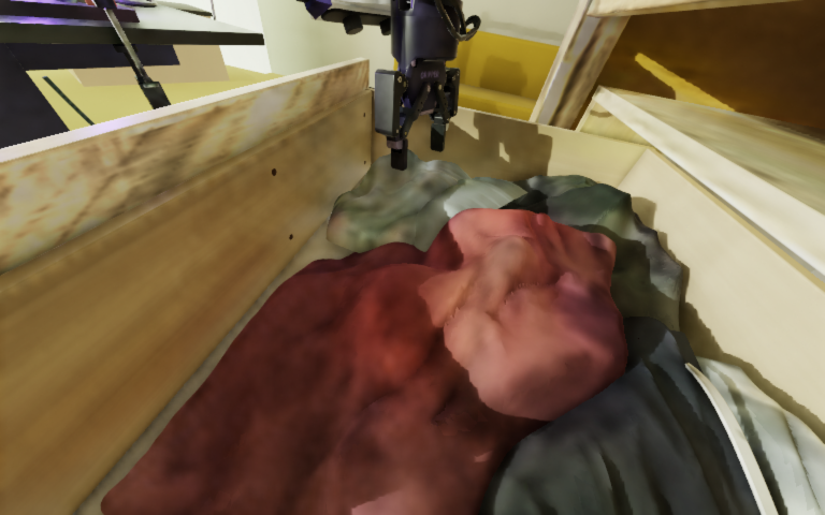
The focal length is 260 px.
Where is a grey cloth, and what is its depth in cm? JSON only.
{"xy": [371, 216], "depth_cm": 32.7}
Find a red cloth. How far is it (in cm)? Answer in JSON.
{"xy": [423, 423], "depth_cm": 14.6}
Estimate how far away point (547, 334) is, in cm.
16.3
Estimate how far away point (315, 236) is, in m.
0.355
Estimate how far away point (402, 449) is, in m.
0.134
